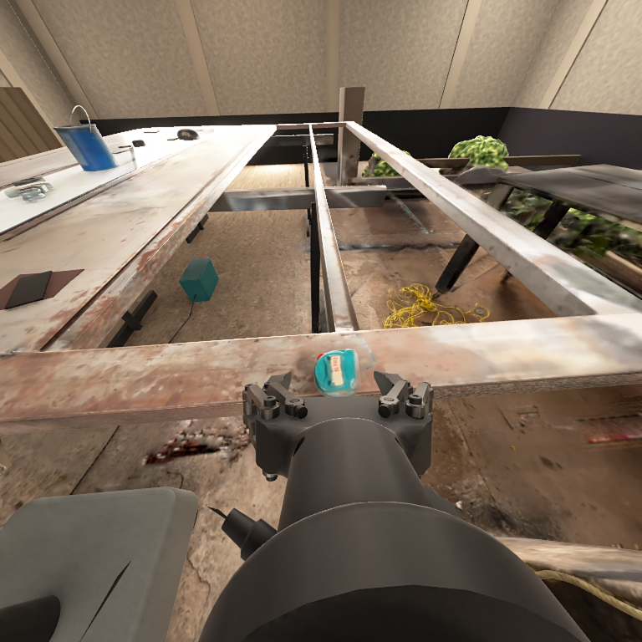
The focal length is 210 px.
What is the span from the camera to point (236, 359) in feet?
1.008

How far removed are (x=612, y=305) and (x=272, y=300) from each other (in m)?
1.752

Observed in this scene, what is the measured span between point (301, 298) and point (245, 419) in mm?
1740

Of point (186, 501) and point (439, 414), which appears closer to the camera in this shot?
point (186, 501)

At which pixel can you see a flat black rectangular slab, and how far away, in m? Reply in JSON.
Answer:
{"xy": [23, 295], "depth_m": 0.408}

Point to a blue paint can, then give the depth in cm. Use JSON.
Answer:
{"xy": [85, 146], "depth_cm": 101.9}

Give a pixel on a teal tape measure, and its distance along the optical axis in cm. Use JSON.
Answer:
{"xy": [329, 377], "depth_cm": 25.1}

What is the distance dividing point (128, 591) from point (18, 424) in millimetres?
771

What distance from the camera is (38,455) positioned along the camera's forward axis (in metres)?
1.089

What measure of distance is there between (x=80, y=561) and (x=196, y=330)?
1202 mm

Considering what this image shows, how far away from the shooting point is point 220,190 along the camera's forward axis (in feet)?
3.067

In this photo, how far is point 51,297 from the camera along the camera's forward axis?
41.2 centimetres

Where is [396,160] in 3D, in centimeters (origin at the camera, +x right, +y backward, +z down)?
(42.0, -118.2, -88.9)

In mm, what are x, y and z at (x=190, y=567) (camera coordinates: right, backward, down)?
(-504, -819, 948)

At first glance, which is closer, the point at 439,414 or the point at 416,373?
the point at 416,373

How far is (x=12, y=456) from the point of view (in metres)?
1.086

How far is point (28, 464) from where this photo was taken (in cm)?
106.2

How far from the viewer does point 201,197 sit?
2.630 ft

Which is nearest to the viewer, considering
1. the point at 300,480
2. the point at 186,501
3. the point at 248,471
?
the point at 300,480

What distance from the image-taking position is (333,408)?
121mm
